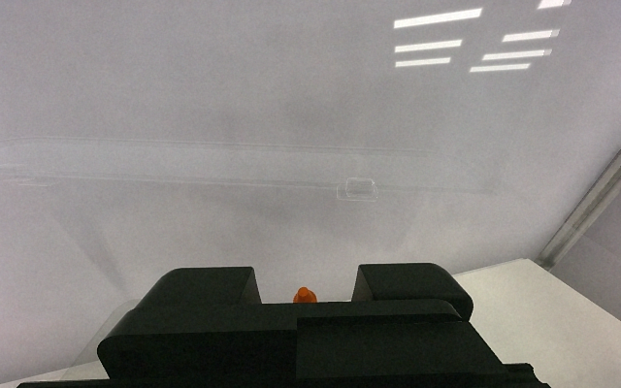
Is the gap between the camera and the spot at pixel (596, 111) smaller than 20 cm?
no
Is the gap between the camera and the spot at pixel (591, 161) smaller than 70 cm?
yes
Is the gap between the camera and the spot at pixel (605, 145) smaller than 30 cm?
no
